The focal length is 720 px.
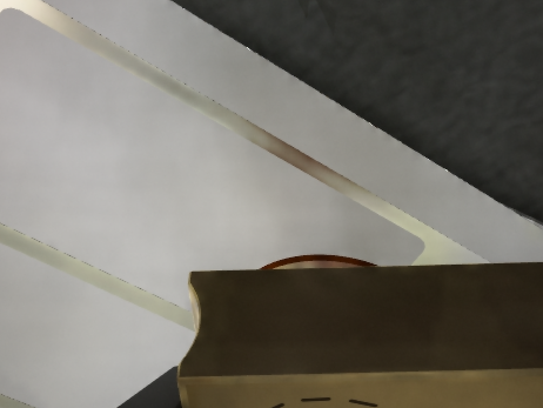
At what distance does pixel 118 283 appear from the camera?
16.2 centimetres

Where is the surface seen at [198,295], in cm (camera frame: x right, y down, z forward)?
(-0.9, 1.2, 9.3)

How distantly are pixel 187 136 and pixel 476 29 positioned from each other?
59mm

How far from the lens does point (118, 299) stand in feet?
0.54

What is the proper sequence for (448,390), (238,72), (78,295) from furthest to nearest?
(78,295) > (238,72) > (448,390)

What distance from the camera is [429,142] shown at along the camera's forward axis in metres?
0.15

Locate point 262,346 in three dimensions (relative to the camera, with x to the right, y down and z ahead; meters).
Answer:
(-0.001, 0.017, 0.086)

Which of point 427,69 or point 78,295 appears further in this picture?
point 78,295

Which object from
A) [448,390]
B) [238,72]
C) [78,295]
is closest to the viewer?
[448,390]

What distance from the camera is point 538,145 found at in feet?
0.49

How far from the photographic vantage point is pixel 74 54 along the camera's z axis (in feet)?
0.43

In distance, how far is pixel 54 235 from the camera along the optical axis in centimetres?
15.4

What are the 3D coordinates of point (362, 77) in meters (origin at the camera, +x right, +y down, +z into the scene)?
(0.018, -0.025, 0.141)

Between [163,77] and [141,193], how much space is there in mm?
27

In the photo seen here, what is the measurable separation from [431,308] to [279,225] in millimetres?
66

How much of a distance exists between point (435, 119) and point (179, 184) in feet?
0.18

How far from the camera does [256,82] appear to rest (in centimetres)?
13.4

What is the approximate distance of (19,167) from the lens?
14.5 cm

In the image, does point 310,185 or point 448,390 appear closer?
point 448,390

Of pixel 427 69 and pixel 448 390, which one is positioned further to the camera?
pixel 427 69

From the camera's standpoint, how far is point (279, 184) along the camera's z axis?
5.78 inches

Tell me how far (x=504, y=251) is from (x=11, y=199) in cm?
10.6

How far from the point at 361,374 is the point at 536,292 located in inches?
1.04
